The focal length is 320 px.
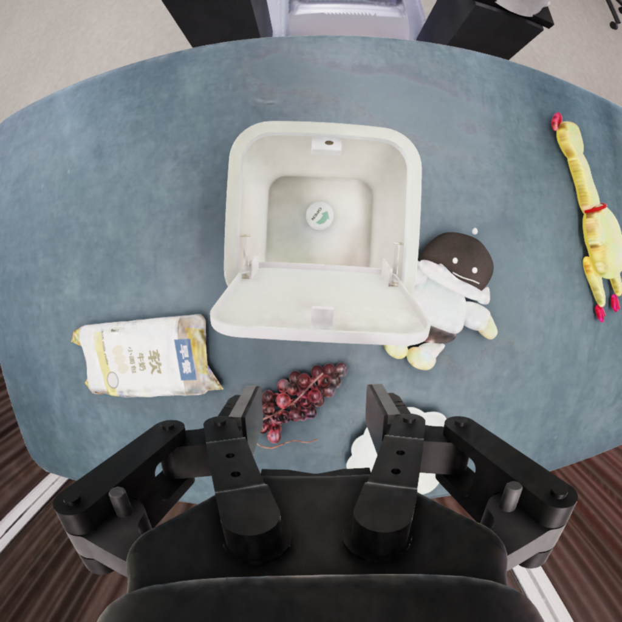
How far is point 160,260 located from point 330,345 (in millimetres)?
246

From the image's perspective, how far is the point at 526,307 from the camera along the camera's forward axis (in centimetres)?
39.1

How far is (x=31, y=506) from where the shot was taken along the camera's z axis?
449 mm

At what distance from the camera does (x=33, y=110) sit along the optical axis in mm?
328

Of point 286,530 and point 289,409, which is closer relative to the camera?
point 286,530

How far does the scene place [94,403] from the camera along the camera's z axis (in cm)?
42.6

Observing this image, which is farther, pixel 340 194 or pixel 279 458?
pixel 279 458

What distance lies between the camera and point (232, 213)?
215 millimetres

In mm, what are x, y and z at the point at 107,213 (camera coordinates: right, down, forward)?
(-281, -134, 369)

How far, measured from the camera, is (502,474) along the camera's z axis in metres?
0.071

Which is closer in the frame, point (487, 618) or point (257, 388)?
point (487, 618)

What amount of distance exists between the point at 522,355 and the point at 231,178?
1.471 ft

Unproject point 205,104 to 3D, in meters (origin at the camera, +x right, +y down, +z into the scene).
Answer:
(-0.137, -0.266, 0.341)

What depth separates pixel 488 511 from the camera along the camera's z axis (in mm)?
65

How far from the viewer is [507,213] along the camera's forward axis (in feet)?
1.201

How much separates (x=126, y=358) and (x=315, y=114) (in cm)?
38.7

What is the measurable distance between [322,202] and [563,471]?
0.813m
